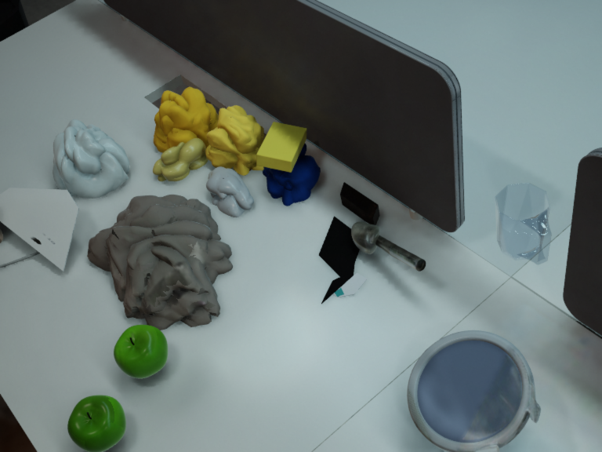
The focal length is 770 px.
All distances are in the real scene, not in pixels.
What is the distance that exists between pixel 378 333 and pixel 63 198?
24.64 inches

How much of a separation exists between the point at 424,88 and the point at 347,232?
0.331 metres

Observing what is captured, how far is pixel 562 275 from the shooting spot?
3.867 feet

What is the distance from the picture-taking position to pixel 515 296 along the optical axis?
3.832 feet

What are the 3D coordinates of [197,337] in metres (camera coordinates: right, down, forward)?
(-0.164, 0.176, 1.221)

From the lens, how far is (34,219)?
1.401 metres

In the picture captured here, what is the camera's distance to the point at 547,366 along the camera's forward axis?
3.544ft

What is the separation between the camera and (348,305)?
1.211m

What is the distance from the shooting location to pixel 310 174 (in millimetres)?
1366

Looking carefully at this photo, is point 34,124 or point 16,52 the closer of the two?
point 34,124

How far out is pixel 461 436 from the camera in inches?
37.65

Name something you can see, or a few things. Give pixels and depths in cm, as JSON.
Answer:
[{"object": "metal handled utensil", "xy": [362, 238], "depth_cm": 124.6}, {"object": "grey crumpled cloth", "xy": [183, 278], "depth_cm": 122.7}, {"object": "green apple", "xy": [142, 341], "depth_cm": 115.0}, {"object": "white flat panel", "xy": [39, 214], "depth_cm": 139.9}, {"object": "round food container", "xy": [447, 389], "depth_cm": 99.7}]

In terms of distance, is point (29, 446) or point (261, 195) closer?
point (261, 195)

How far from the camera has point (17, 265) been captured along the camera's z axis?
1.399m

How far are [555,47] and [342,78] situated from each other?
0.562 m

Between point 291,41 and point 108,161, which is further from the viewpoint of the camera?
point 108,161

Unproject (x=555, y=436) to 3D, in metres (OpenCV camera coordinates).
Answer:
(0.333, 0.276, 1.011)

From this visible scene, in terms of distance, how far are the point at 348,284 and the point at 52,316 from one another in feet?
1.650
